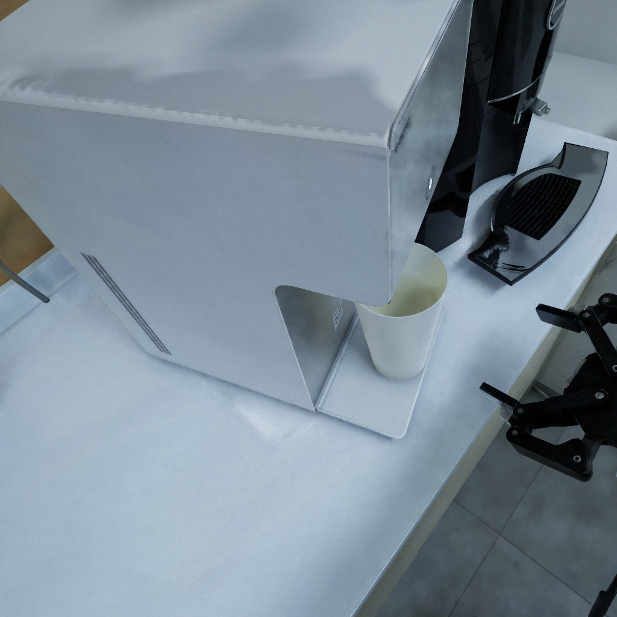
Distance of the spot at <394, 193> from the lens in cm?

Roughly 23.3 cm

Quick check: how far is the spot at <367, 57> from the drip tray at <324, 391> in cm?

Roughly 36.7 cm

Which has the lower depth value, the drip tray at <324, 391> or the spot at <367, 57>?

The spot at <367, 57>

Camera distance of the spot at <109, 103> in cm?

Roughly 25.3 cm

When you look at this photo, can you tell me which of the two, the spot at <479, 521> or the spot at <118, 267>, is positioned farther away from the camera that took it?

The spot at <479, 521>

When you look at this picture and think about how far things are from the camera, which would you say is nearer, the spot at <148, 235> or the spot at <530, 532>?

The spot at <148, 235>

